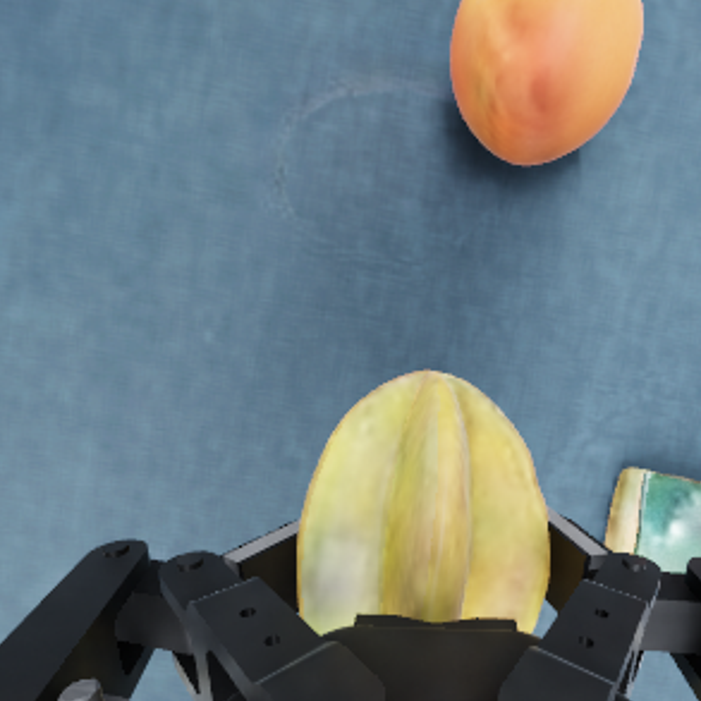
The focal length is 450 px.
Measure point x=448, y=307 to the orange fruit at x=573, y=29, straight line. Roughly is fine. Reply in plain English. -> Approximately 12 cm.
Check whether the distance from the camera to the orange fruit at x=573, y=29 is below 30 cm. -> yes
Estimate the distance between the camera and point x=448, y=307. Roughly is fine. Reply in plain English. -> The depth is 25 cm.
